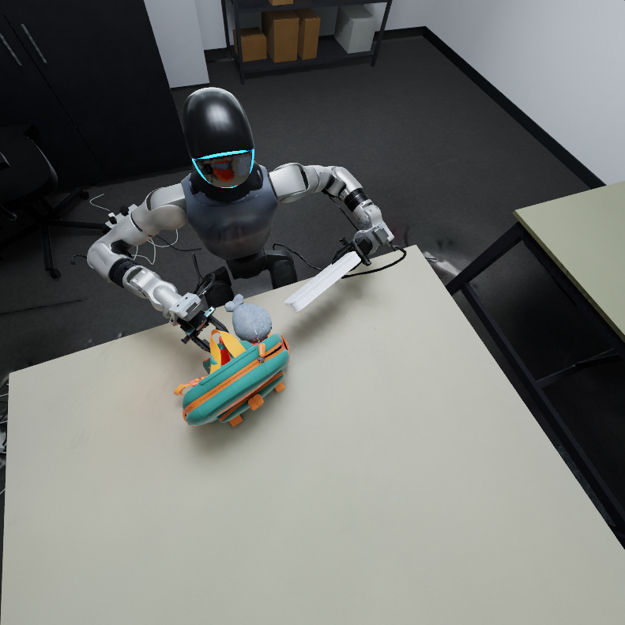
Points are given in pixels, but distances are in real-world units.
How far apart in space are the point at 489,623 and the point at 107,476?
0.826 m

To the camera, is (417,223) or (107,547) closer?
(107,547)

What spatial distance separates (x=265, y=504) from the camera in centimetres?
67.2

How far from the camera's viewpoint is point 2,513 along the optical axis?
1.202 meters

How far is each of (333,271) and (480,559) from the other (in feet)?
2.238

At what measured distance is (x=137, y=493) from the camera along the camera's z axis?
646 mm

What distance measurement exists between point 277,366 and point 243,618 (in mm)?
473

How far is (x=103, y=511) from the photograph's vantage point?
0.628m

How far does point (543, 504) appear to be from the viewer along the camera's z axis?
750 millimetres

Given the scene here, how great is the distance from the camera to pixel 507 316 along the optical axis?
6.029 ft

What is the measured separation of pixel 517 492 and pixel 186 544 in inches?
29.10

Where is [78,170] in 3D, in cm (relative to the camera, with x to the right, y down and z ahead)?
(-148.3, -92.2, 164.2)

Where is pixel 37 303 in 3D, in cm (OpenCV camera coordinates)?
(-150.9, -8.1, 149.6)

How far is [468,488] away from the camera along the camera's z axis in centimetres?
73.9

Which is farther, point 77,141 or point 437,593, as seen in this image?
point 77,141

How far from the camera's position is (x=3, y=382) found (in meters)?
1.353

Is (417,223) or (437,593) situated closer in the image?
(437,593)
